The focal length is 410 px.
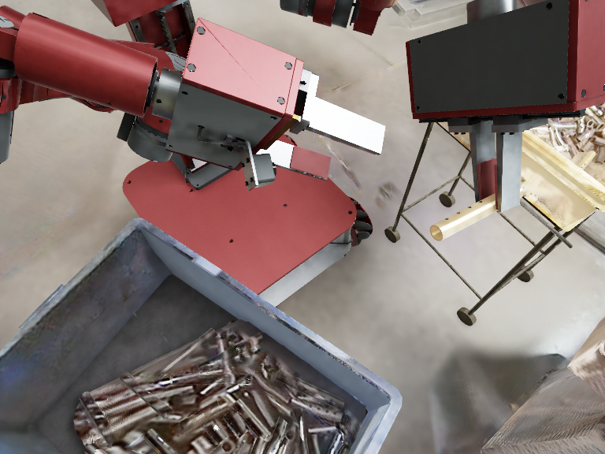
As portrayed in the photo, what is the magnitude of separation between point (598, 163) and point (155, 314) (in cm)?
98.6

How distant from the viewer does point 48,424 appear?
0.615 metres

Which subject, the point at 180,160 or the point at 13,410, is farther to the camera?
the point at 180,160

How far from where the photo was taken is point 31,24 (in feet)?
0.889

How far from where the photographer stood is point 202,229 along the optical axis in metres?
1.212

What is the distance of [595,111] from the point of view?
3.045 feet

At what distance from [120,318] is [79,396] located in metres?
0.128

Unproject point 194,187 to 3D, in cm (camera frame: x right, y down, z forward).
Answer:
(-33.3, -12.3, 127.2)

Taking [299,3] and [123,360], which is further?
[123,360]

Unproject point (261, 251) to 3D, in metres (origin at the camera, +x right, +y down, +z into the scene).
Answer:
(-0.118, 0.069, 1.173)

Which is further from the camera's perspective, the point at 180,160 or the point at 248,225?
the point at 180,160

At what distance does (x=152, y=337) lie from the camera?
67.8 cm

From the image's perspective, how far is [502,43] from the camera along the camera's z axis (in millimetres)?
308

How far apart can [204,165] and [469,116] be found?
1.025 metres

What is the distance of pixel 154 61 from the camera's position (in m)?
0.301

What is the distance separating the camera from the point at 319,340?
1.763ft

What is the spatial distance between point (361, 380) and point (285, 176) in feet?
2.854
